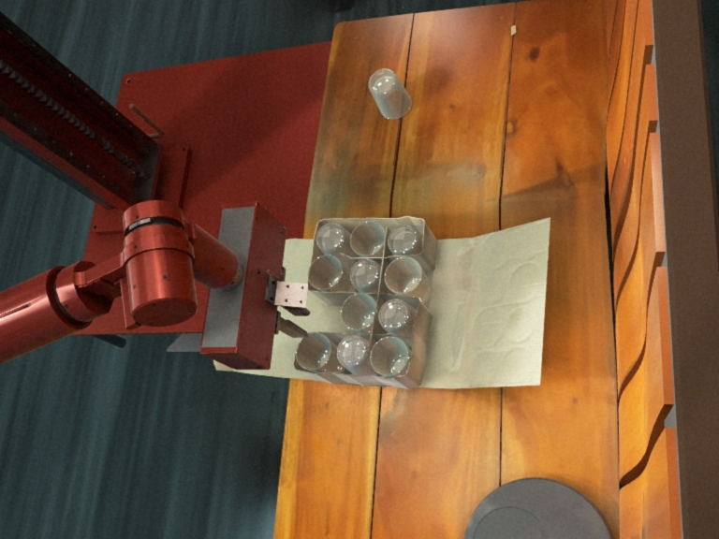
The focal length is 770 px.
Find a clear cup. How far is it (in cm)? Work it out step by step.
Pixel: (389, 104)
Edge pixels: (378, 70), (402, 116)
Apparent size = √((402 - 378)² + (116 - 70)²) = 52 px
Physical size ≈ 7.8 cm
Distance from the camera = focal length × physical size / apparent size = 770 × 7.8 / 52 = 115.5 cm
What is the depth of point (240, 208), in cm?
80.6
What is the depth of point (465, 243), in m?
1.014
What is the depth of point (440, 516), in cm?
91.4
